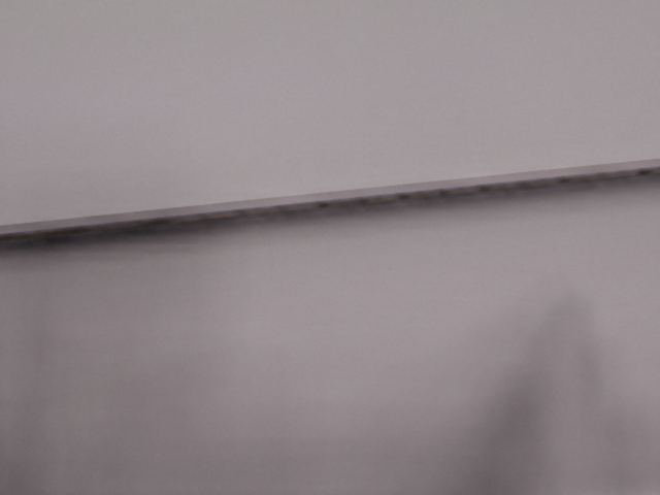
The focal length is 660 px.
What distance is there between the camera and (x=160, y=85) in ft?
0.325

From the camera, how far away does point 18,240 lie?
101 millimetres

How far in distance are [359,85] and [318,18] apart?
0.013 meters

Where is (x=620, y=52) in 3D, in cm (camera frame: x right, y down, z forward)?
(4.5, -3.0, 10.3)

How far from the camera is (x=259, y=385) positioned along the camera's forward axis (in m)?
0.100

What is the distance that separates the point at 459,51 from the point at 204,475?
0.075 meters

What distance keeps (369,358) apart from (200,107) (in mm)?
46

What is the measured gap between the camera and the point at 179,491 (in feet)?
0.321

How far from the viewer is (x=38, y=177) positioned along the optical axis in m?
0.096

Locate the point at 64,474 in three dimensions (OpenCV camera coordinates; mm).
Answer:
(-39, 33, 97)

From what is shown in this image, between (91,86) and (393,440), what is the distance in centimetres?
7.0

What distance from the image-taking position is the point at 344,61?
101mm

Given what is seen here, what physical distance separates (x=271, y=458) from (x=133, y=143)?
0.167ft

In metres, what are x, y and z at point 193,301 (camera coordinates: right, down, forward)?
(-0.021, 0.008, 0.102)

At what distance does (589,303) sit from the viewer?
0.342 ft

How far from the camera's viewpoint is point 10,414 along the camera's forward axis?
9.8cm

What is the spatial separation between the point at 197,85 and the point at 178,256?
26 millimetres

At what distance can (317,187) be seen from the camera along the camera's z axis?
0.097 meters
